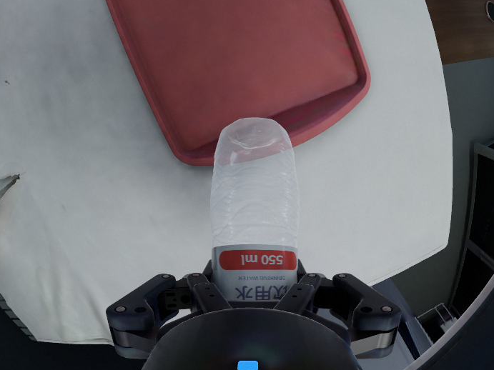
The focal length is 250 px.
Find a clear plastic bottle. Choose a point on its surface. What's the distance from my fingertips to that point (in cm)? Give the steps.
Where the fingertips would meet: at (254, 269), depth ≈ 19.7 cm
Clear plastic bottle: at (238, 203), depth ≈ 16.8 cm
Forward = object depth − fingertip depth = 16.8 − 19.7 = -2.9 cm
Right of the fingertips ≈ -1.0 cm
Down from the fingertips ≈ -5.8 cm
Straight-line distance = √(forward² + right² + down²) = √((-2.9)² + (-1.0)² + (-5.8)²) = 6.6 cm
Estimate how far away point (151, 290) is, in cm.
12.0
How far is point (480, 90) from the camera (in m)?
1.035
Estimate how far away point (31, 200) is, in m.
0.306
